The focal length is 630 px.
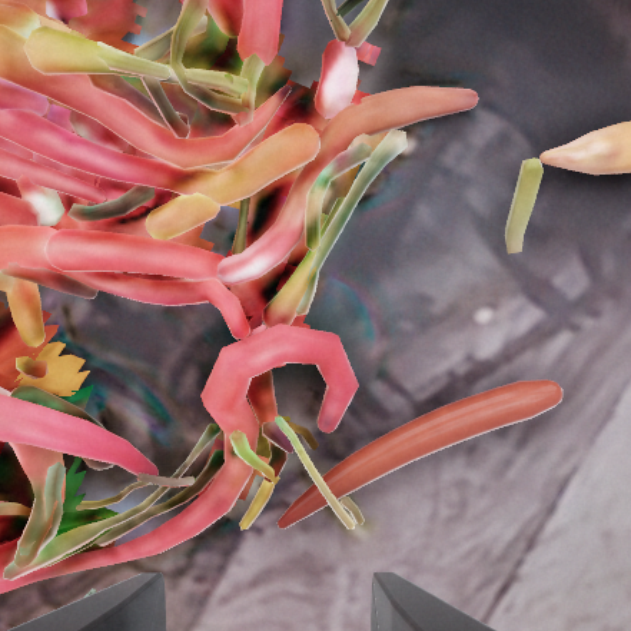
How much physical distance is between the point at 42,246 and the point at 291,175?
0.165 feet

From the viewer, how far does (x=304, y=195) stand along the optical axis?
0.130 meters

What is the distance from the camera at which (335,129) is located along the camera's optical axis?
12.5 centimetres

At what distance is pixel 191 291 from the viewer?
5.08 inches

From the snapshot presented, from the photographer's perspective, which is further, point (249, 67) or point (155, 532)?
point (155, 532)

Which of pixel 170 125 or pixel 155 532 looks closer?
pixel 170 125

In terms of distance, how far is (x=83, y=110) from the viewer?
113 mm

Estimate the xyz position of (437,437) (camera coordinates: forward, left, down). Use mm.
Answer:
(134, -26, 26)

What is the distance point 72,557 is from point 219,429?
46mm

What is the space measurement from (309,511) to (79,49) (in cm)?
10.1

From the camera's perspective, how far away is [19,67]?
104mm

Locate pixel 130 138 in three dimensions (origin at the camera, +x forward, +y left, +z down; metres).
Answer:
(0.118, 0.034, -0.033)

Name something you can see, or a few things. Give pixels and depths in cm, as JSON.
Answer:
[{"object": "red chili", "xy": [269, 351], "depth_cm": 12.5}]

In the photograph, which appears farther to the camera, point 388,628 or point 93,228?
point 93,228

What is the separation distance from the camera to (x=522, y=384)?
0.135 meters

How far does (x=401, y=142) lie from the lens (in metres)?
0.126

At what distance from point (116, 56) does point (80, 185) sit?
2.8cm

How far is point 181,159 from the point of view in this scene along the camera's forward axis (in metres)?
0.121
